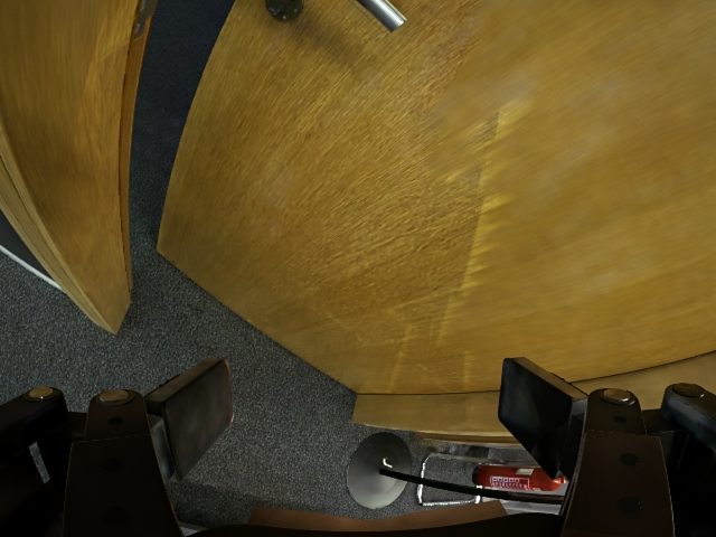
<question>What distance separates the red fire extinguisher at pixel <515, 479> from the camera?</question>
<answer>Its depth is about 1084mm.</answer>
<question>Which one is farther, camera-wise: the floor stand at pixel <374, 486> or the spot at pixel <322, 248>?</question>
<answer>The farther one is the floor stand at pixel <374, 486>.</answer>
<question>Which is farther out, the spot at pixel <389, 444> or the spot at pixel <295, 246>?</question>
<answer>The spot at pixel <389, 444> is more distant.</answer>
